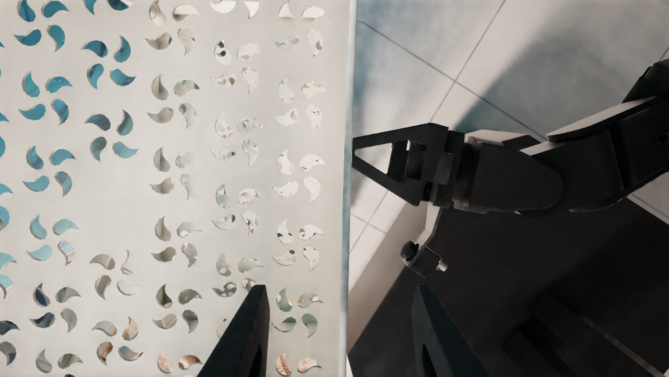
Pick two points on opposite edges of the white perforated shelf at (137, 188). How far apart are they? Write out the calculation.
Real size ≈ 13.4 cm
Edges: (9, 188), (350, 188)
Size in the image = 350 - 9 = 341 px
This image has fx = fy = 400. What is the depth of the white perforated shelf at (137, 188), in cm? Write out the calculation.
Depth = focal length · real size / size in the image = 400 · 13.4 / 341 = 15.7 cm
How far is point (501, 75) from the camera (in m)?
0.95
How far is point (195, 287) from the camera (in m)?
0.16
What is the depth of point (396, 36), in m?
0.92
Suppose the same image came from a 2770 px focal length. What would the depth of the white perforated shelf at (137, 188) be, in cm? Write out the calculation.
Depth = focal length · real size / size in the image = 2770 · 13.4 / 341 = 108.9 cm
